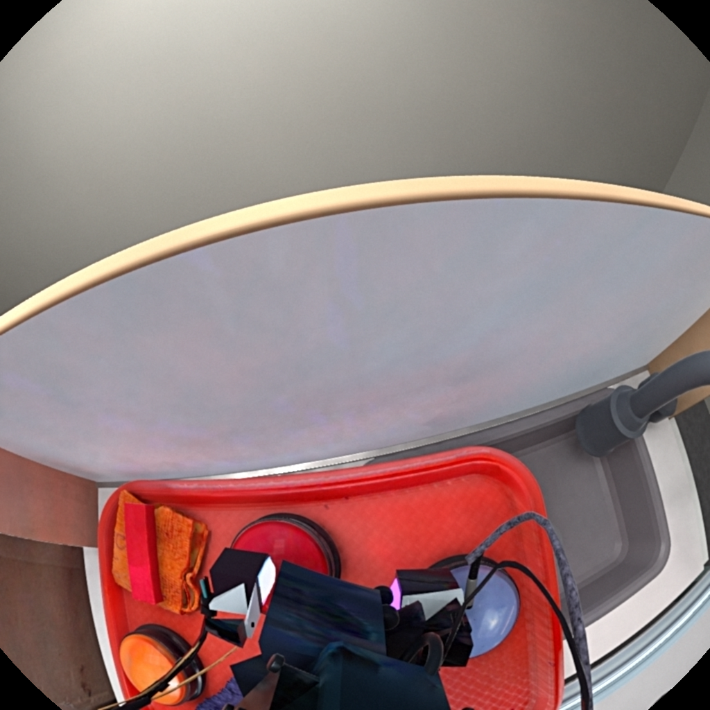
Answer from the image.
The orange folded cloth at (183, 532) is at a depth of 7.7 inches.
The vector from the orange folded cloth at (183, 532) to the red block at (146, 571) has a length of 1.9 inches.
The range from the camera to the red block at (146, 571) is 6.5 inches.
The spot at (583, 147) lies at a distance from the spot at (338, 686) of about 53.6 inches.
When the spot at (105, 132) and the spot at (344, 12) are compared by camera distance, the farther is the spot at (105, 132).
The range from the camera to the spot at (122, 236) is 30.9 inches.
